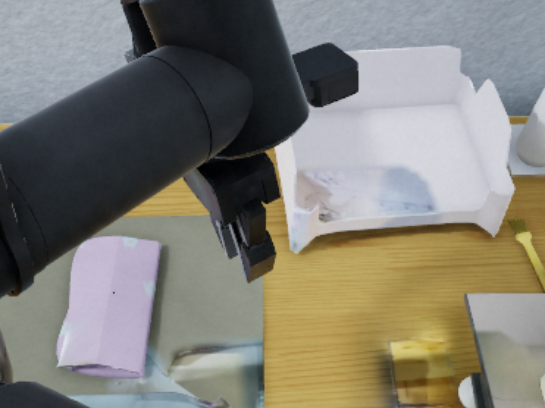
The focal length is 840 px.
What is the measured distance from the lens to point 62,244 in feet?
1.451

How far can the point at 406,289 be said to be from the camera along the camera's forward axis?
928mm

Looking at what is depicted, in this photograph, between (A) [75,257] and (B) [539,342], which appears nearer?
(B) [539,342]

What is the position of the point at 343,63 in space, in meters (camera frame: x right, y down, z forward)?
(0.057, -0.114, 0.679)

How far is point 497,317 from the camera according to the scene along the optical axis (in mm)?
784

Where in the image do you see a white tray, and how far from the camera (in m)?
(422,150), 1.020 m

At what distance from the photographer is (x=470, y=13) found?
3.398 ft

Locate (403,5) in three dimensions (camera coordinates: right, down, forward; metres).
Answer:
(0.159, -0.242, 1.019)

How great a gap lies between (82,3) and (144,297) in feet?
1.186

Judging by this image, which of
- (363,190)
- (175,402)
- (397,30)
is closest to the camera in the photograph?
(175,402)

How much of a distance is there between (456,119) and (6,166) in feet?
2.418

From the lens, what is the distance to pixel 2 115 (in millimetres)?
1123

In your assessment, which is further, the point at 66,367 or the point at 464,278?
the point at 464,278

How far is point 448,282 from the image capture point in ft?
3.071

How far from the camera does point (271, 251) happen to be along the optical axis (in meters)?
0.722

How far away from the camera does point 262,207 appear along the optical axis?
2.209 ft

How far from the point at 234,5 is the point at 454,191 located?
1.819ft

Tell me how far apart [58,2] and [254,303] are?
0.424 metres
